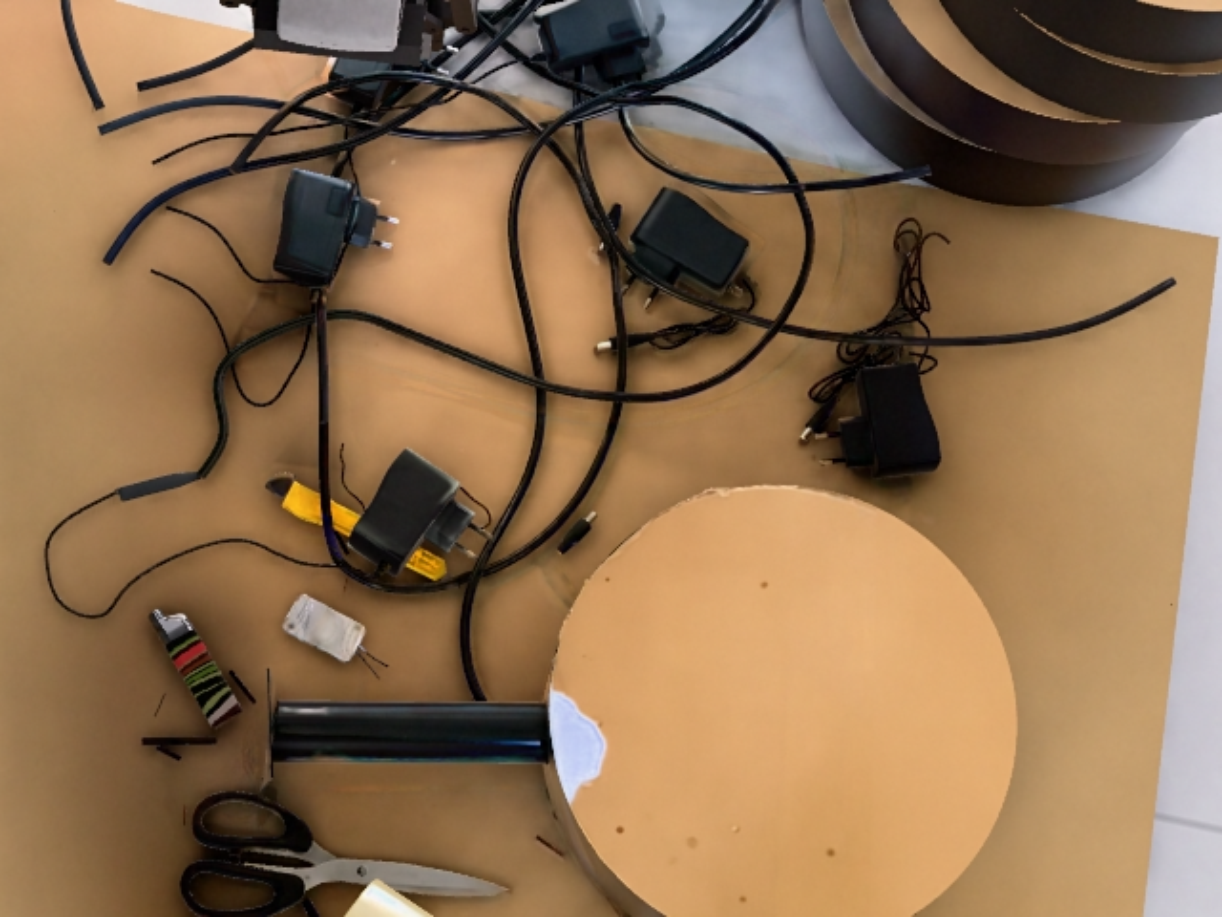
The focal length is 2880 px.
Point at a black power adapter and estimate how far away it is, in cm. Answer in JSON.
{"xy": [663, 228], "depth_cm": 200.1}
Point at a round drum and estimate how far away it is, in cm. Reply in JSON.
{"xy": [1001, 104], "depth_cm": 192.0}
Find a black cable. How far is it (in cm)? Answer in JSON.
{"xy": [323, 419], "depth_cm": 193.6}
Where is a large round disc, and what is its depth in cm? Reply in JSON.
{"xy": [779, 660], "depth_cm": 187.0}
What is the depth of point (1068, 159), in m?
1.98
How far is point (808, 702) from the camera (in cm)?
186.3
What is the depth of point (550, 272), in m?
2.02
